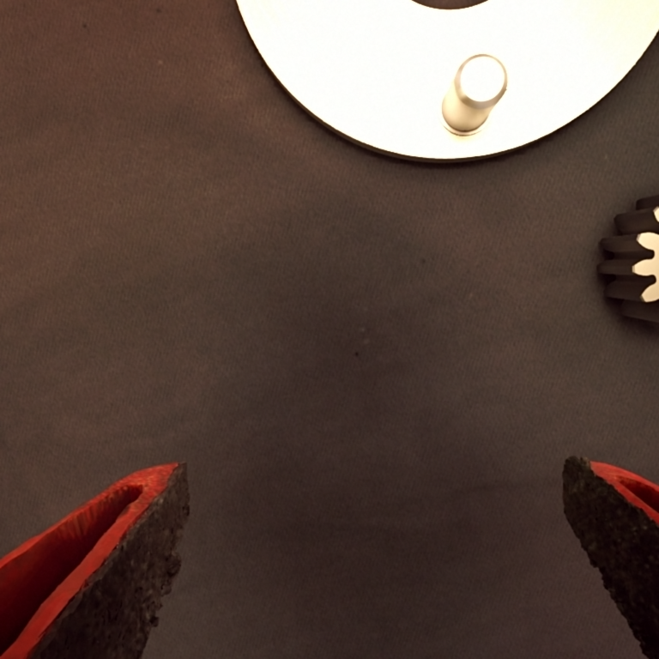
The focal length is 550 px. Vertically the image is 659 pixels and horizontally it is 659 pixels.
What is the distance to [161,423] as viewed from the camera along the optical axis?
0.641 ft

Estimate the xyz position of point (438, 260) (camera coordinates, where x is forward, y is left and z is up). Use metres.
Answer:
(0.182, -0.036, 0.023)

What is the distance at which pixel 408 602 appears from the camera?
197mm

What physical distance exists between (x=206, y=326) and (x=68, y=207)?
0.062 metres

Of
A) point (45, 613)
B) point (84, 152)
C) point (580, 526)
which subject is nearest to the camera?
point (45, 613)

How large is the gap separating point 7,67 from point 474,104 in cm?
15.4

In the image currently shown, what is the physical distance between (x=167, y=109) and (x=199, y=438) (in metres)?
0.113

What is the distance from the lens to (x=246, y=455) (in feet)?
0.638

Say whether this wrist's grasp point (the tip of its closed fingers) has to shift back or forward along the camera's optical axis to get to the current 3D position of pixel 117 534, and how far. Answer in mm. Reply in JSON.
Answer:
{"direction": "back", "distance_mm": 27}

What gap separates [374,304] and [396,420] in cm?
4.1

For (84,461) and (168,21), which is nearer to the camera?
(168,21)

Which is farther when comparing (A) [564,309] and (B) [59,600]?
(A) [564,309]

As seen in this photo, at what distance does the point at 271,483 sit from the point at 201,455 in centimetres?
2.7

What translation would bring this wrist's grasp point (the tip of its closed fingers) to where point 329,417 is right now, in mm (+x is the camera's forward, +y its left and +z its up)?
(94, 8, 2)

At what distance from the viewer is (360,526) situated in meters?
0.195

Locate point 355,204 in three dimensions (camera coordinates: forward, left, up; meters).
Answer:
(0.182, -0.009, 0.041)

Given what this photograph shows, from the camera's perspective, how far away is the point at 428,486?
0.627 feet

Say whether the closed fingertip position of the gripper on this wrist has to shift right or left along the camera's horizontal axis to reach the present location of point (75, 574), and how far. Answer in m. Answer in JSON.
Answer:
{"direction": "left", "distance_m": 0.036}

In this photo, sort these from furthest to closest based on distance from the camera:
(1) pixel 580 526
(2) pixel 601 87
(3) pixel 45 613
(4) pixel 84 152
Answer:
(4) pixel 84 152
(2) pixel 601 87
(1) pixel 580 526
(3) pixel 45 613

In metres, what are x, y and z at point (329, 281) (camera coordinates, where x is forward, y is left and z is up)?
(0.185, 0.000, 0.016)

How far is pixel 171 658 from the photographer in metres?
0.206

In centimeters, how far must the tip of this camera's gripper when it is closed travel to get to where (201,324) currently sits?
11.2

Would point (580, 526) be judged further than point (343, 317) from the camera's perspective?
No

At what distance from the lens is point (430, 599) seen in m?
0.196

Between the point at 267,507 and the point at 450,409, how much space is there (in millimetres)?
74

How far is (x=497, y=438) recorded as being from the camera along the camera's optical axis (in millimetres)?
187

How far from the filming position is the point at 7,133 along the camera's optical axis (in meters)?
0.187
